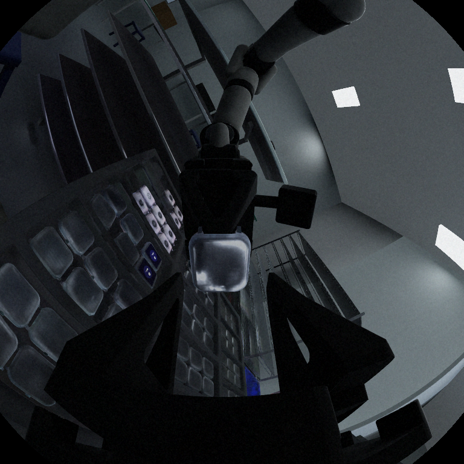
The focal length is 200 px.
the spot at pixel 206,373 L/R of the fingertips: Left.
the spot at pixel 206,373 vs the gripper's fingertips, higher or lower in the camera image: Lower.
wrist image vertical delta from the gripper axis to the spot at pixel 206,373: Down 30 centimetres.
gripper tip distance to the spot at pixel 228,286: 2 centimetres.
